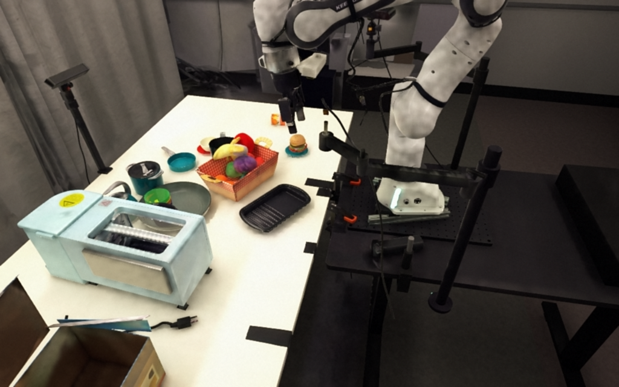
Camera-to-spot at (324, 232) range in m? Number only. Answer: 2.4
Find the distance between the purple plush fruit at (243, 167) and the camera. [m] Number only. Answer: 1.4
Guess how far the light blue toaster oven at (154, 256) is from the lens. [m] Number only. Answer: 0.9
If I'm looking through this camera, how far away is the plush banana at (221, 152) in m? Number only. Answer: 1.4
